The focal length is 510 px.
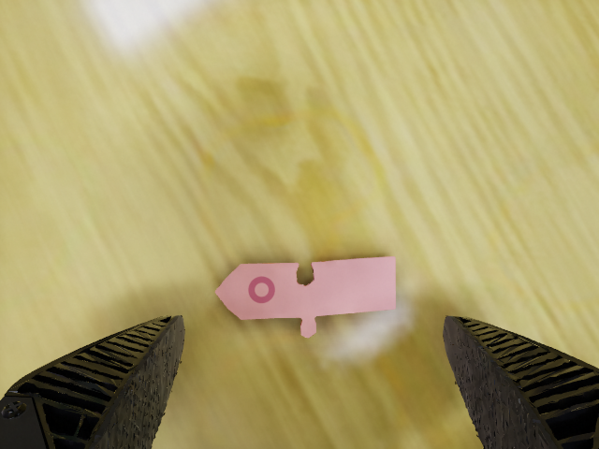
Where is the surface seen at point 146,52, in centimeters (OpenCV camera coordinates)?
(-6.3, -7.0, 21.0)

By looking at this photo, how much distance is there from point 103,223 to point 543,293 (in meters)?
0.174

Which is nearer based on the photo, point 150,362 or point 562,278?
point 150,362

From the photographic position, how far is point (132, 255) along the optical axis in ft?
0.661

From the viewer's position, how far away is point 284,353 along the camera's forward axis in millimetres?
198

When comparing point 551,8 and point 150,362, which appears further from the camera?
point 551,8

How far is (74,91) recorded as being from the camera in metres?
0.208

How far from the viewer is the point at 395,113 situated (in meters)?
0.207

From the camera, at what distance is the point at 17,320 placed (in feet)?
0.653

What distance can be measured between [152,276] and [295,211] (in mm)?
61

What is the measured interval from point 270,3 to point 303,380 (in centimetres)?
15.2

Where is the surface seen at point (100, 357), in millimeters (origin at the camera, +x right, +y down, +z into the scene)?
(-49, 33, 128)

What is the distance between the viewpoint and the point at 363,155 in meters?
0.206

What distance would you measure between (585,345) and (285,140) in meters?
0.141

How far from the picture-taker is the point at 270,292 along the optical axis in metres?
0.192

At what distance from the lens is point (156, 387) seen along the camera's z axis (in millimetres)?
135

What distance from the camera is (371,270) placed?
0.634ft

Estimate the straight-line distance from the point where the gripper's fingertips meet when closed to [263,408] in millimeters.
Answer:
51

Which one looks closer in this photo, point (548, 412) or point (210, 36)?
point (548, 412)

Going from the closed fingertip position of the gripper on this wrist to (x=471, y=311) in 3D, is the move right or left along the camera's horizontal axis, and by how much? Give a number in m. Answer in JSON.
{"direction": "right", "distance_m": 0.062}

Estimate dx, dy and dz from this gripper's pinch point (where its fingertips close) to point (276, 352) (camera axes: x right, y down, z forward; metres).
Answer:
(-0.013, 0.021, 0.024)

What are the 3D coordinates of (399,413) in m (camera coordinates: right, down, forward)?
(0.038, 0.072, 0.195)

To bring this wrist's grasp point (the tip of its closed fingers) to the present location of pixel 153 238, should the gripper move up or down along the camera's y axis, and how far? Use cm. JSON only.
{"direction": "up", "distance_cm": 2.2}

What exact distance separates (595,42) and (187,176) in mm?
175

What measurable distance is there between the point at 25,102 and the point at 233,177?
0.090 m
